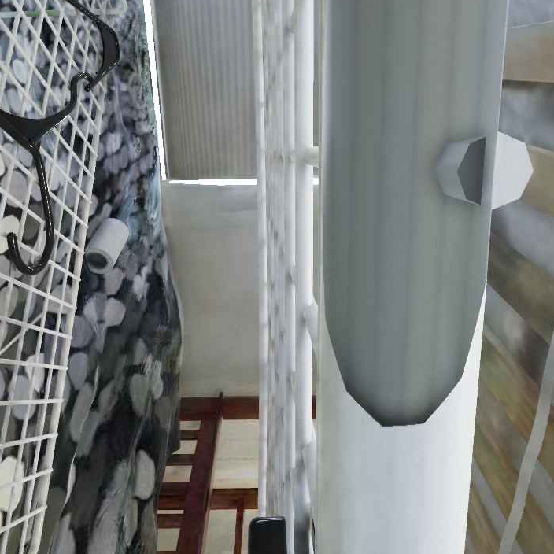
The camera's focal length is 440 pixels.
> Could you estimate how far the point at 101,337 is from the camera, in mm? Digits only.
834
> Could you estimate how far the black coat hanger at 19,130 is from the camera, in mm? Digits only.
294
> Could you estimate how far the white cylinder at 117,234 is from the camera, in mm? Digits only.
852
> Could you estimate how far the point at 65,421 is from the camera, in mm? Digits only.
659
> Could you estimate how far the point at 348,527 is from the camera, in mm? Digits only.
19
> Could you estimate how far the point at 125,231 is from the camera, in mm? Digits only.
879
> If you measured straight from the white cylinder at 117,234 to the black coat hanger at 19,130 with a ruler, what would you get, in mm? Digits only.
574
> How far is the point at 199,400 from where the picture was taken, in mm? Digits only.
1657
